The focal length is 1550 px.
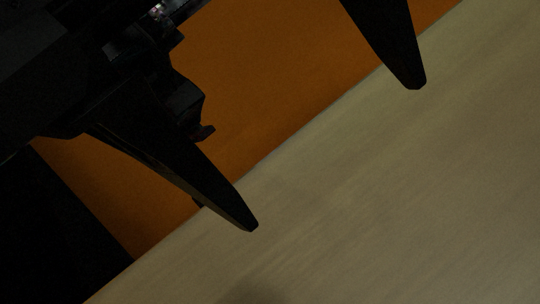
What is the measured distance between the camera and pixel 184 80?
2.869 feet

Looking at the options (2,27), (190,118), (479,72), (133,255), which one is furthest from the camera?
(133,255)

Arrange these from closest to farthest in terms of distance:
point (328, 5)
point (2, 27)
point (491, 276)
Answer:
point (2, 27) < point (491, 276) < point (328, 5)

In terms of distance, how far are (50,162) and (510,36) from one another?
0.889 meters

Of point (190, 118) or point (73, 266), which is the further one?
point (73, 266)

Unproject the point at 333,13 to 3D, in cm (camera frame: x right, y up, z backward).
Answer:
(7.1, 15.4, -172.7)

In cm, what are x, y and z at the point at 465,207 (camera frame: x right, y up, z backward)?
(10.1, -2.8, -80.0)

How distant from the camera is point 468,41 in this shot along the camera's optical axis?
845 millimetres

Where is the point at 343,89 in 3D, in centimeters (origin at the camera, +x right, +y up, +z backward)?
(8.0, 6.8, -168.3)

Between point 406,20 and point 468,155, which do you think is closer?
point 406,20

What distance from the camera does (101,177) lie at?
1.642 m

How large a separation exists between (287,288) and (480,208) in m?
0.108

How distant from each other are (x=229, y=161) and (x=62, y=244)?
527 millimetres

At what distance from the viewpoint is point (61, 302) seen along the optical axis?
47.46 inches

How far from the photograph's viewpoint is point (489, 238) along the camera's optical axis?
79.1cm

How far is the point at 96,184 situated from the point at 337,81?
0.284 metres

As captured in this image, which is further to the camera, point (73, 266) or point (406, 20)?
point (73, 266)

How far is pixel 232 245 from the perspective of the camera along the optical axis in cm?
79.4

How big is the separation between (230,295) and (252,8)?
979 mm

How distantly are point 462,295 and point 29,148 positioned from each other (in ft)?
3.134

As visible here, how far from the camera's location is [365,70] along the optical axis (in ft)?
5.553

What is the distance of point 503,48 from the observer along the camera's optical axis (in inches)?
33.15

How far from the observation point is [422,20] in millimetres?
1720
